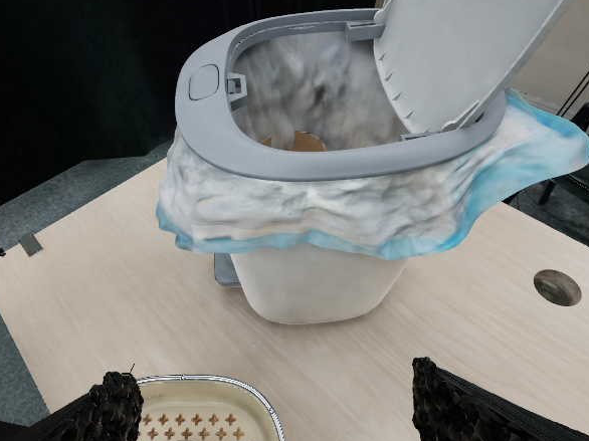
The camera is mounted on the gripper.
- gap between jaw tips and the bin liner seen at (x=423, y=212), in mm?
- about 161 mm
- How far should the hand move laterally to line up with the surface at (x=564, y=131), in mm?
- right by 173 mm
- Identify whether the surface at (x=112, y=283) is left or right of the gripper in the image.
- left
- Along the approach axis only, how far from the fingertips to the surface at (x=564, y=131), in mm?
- about 133 mm
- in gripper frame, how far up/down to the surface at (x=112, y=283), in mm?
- down by 125 mm
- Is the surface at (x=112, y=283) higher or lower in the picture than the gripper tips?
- higher
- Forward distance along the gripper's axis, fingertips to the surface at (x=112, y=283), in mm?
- about 319 mm
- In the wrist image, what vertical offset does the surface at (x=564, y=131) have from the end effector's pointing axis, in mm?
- up by 66 mm
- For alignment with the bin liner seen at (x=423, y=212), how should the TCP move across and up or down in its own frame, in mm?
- right by 97 mm, up by 19 mm
